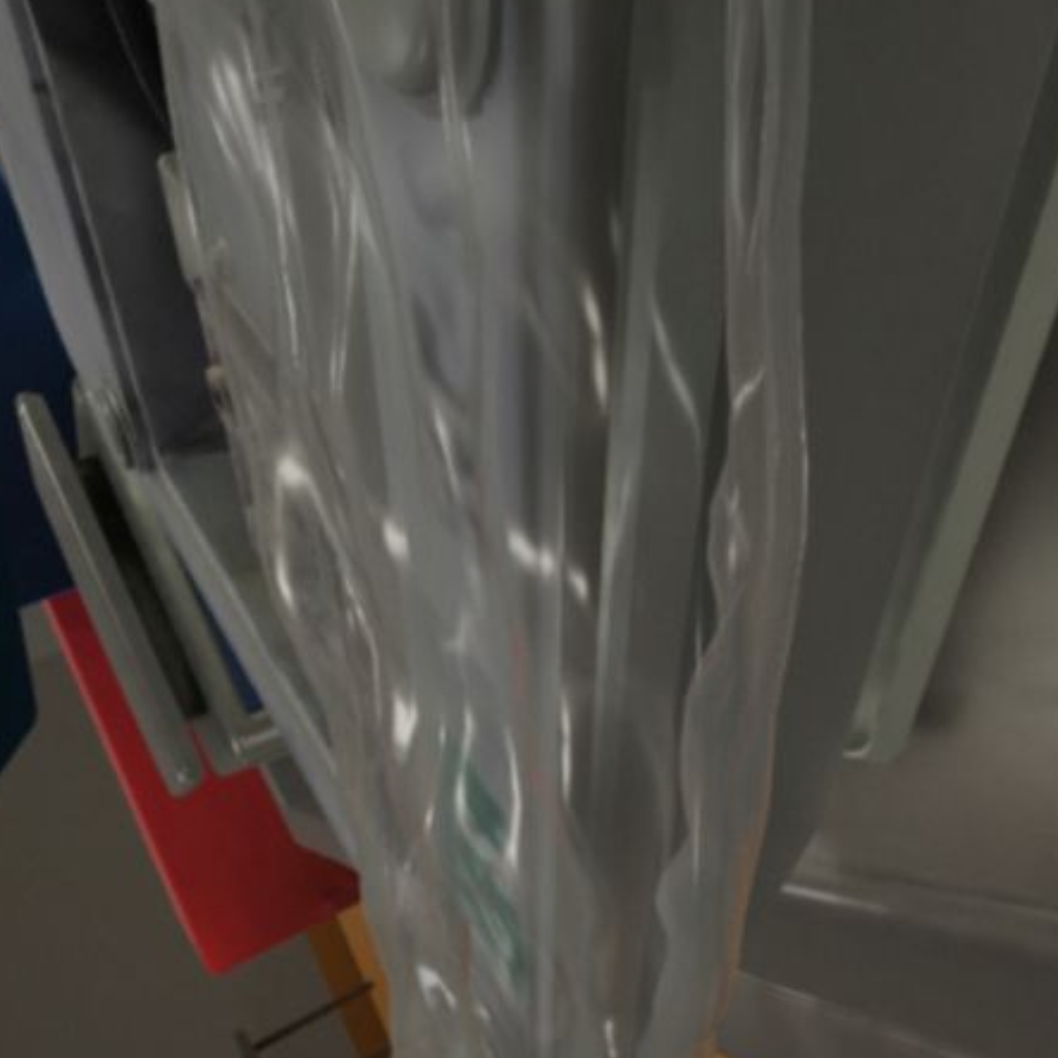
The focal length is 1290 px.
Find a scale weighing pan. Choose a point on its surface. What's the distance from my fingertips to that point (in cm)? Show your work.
Where the fingertips would meet: at (591, 567), depth ~ 8.5 cm
Scale weighing pan: at (161, 710), depth ~ 65.5 cm
Forward = object depth - fingertip depth = 65.5 - 8.5 = 57.0 cm
Right of the fingertips ~ -22.8 cm
Down from the fingertips ~ 8.4 cm
Total distance = sqrt(forward**2 + right**2 + down**2) = sqrt(57.0**2 + (-22.8)**2 + 8.4**2) = 62.0 cm
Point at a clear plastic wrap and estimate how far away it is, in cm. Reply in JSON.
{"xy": [591, 567], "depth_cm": 8.3}
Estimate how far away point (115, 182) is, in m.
0.28
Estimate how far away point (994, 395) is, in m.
0.21
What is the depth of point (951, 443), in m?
0.23
